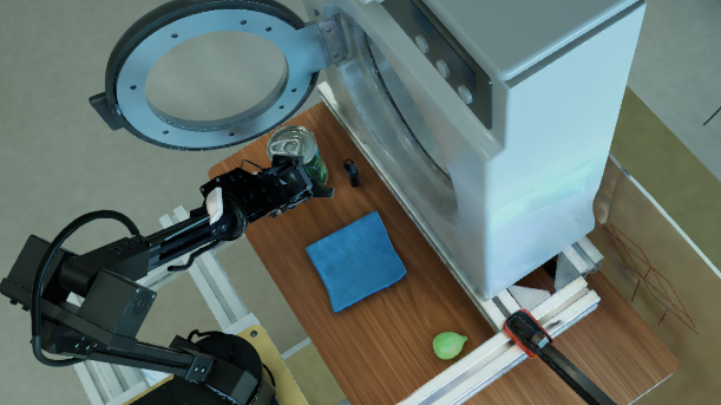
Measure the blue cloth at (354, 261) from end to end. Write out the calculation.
Actual size ≈ 10.6 cm
Opposite edges: (321, 279), (391, 243)
Apparent size = √((391 - 321)² + (279 - 243)²) = 79 px
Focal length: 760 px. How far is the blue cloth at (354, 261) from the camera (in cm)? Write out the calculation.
Distance from the camera = focal length × actual size / apparent size = 760 × 10.6 / 79 = 102.0 cm
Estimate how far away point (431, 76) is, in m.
0.67
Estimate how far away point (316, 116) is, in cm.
113.2
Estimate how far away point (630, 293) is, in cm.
106.9
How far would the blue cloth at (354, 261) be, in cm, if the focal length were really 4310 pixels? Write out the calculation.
Distance from the camera = focal length × actual size / apparent size = 4310 × 10.6 / 79 = 578.3 cm
